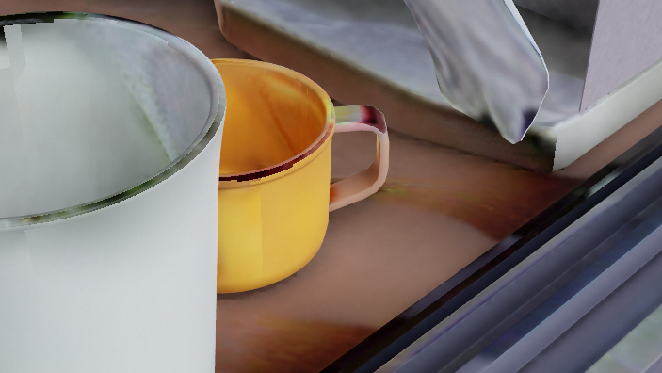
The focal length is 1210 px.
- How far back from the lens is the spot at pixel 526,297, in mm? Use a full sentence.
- Judging by eye, the spot at pixel 526,297 is 345 millimeters from the camera.
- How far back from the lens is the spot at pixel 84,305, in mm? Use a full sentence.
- Judging by eye, the spot at pixel 84,305 is 245 millimeters from the camera.
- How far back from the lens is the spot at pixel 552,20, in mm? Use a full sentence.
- Judging by eye, the spot at pixel 552,20 is 471 millimeters from the camera.
